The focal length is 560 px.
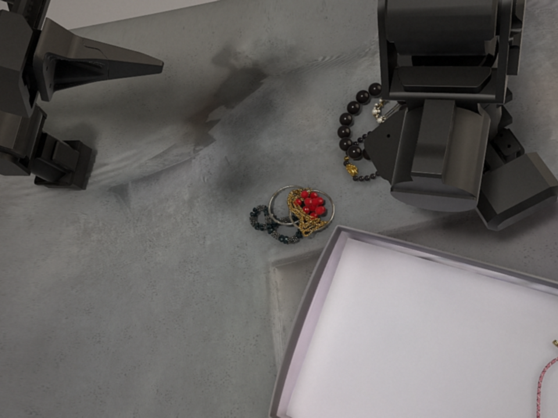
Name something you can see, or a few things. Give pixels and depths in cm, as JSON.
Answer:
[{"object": "dark bead bracelet", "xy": [272, 231], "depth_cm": 62.2}, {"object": "large black bead bracelet", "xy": [364, 94], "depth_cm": 62.6}, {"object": "gold chain", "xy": [314, 201], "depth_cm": 60.2}]

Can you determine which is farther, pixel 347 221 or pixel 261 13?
pixel 261 13

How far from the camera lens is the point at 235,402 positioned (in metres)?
0.585

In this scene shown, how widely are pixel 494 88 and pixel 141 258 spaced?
47.1 cm

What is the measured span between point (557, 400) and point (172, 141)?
1.720 feet

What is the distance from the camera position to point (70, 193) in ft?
2.518

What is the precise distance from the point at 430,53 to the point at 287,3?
477mm

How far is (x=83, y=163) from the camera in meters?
0.755

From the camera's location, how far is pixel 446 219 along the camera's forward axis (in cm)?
56.4

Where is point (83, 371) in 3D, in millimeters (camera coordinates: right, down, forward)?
(-234, 195, 662)

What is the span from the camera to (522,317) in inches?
19.96

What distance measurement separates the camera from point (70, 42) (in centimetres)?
32.8

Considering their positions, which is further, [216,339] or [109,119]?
[109,119]

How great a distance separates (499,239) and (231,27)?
1.543ft

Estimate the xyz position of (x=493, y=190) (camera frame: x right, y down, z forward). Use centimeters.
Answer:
(17.0, -1.5, 44.9)

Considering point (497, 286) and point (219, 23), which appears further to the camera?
point (219, 23)

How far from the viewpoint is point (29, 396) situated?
678mm

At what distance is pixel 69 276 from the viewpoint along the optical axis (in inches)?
28.06
